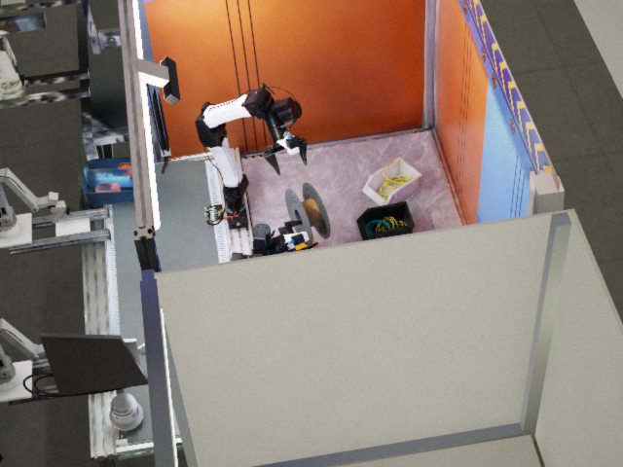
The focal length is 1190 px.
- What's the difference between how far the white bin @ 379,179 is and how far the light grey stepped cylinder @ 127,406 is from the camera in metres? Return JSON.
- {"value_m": 0.65}
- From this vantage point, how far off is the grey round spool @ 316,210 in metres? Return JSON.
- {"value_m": 3.86}
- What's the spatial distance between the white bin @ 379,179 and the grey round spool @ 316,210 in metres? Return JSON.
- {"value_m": 0.47}
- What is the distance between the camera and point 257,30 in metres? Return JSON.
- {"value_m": 4.08}
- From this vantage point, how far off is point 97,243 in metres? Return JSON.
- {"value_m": 4.20}
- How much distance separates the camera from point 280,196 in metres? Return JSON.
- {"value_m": 4.30}
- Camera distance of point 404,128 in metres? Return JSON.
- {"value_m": 4.54}
